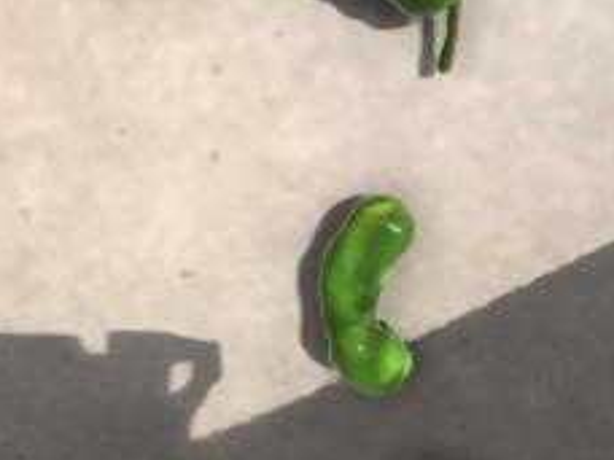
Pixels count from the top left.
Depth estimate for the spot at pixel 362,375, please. Roughly 18.4 cm from the viewpoint.
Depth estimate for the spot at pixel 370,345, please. Roughly 18.4 cm from the viewpoint.
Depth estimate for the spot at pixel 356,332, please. Roughly 18.4 cm from the viewpoint.
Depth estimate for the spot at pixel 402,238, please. Roughly 17.3 cm from the viewpoint.
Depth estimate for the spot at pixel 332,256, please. Roughly 18.1 cm from the viewpoint.
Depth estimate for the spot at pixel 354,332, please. Roughly 18.4 cm from the viewpoint.
